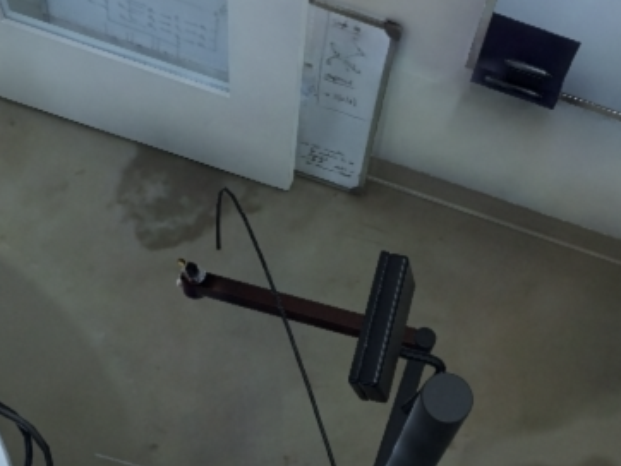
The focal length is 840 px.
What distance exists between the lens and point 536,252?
2.363 metres

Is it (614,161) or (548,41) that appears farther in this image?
(614,161)

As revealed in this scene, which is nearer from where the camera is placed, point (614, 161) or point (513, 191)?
point (614, 161)

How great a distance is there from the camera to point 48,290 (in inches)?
86.87

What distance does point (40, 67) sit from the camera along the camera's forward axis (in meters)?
2.334

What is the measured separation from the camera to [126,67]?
220.9cm

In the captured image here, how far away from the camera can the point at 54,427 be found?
6.638 feet

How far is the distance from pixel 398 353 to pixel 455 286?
1467 millimetres

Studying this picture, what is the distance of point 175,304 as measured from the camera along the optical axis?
86.89 inches

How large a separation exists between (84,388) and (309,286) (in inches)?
23.39

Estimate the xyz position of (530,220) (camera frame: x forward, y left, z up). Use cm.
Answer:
(235.9, -63.3, 3.8)

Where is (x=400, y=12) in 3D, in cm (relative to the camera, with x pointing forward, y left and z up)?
(193.3, -20.8, 50.4)

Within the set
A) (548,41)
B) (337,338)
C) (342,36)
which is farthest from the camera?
(337,338)

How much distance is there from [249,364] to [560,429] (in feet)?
2.644

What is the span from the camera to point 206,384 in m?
2.097

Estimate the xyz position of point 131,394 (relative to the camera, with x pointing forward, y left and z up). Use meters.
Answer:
(2.073, 0.415, -0.385)

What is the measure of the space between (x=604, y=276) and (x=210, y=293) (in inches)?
64.55

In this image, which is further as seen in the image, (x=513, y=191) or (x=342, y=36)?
(x=513, y=191)

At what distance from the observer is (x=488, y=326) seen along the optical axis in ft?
7.306

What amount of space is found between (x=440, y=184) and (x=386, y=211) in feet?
0.560

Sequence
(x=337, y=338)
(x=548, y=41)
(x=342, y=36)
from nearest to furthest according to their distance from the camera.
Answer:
(x=548, y=41), (x=342, y=36), (x=337, y=338)

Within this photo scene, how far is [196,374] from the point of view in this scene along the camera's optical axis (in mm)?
2109

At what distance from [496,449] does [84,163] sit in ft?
4.394
